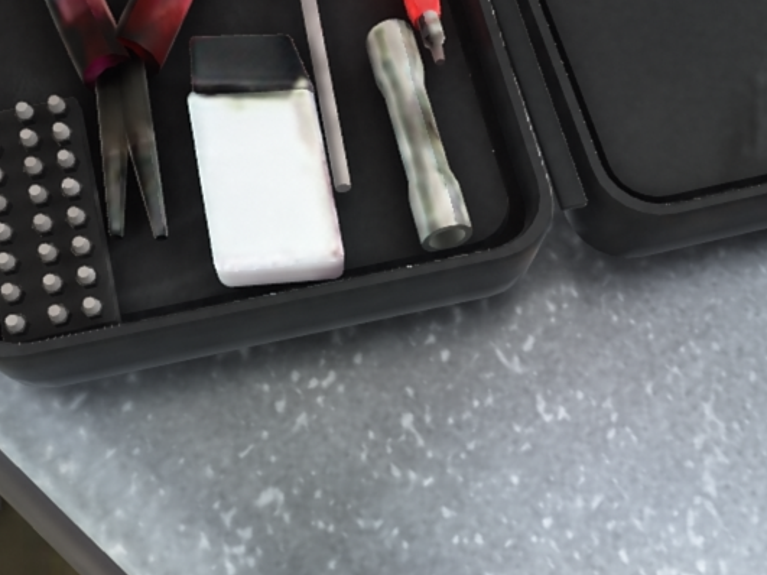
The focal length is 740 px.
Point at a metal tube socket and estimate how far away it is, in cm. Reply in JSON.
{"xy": [405, 104], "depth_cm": 22.0}
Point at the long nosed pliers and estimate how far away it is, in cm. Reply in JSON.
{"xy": [104, 48], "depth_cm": 21.8}
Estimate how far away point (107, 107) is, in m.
0.219
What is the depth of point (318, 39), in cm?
22.8
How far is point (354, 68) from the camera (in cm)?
23.9
